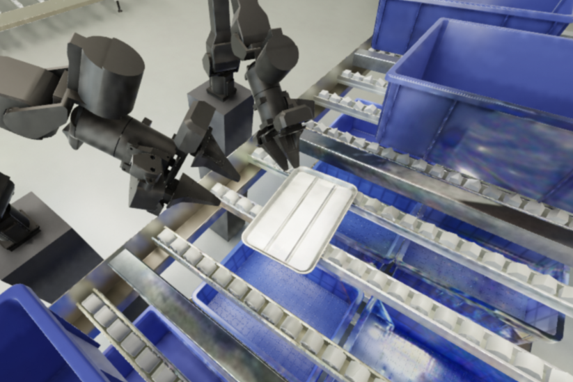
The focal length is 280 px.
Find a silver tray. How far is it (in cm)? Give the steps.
Position in the image: (294, 212)
Edge pixels: (270, 198), (334, 235)
Span in pixels = √((334 − 270)² + (235 − 198)²) = 74 px
Physical span ≈ 15.2 cm
Depth = focal length × physical span ÷ span in pixels = 280 × 15.2 ÷ 74 = 57.5 cm
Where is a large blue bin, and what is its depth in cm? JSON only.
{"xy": [473, 104], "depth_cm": 51.5}
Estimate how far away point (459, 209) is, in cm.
55.3
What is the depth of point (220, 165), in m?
0.371
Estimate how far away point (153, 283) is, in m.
0.476
